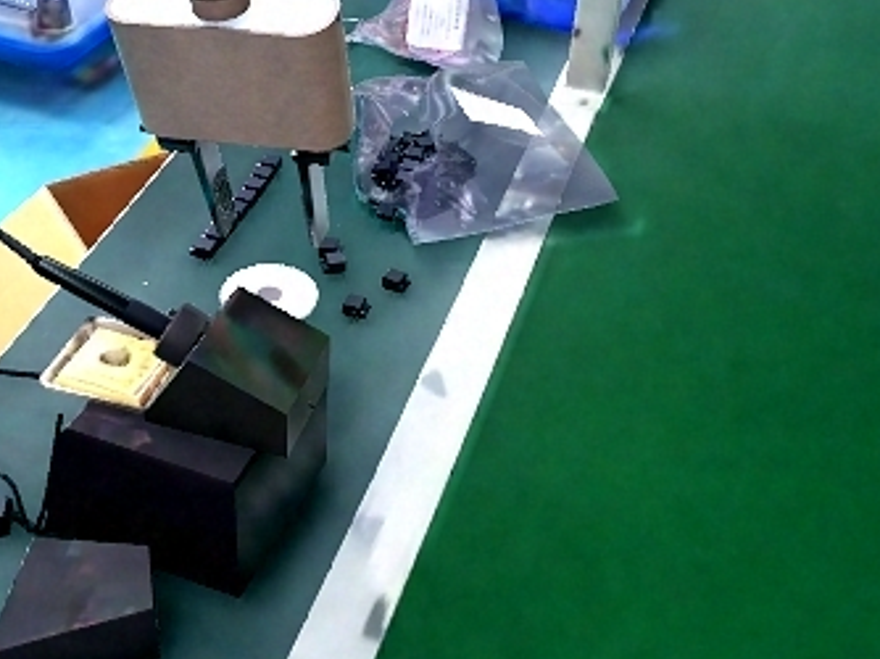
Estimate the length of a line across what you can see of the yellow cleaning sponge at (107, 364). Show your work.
True size ≈ 5.6 cm
Edge pixels: (76, 355), (160, 379)
Size in pixels = √((160 − 76)² + (379 − 355)²) = 87 px
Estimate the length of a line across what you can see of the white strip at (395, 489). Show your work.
True size ≈ 5.1 cm
Edge pixels: (371, 478), (437, 509)
Size in pixels = √((437 − 371)² + (509 − 478)²) = 73 px
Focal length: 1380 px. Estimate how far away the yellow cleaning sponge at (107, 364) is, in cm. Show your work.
Distance = focal length × true size / size in pixels = 1380 × 5.6 / 87 = 88.8 cm
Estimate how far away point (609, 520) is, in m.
0.941
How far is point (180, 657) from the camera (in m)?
0.825
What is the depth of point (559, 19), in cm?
146.4
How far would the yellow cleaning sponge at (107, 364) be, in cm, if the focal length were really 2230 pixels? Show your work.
Distance = focal length × true size / size in pixels = 2230 × 5.6 / 87 = 143.5 cm
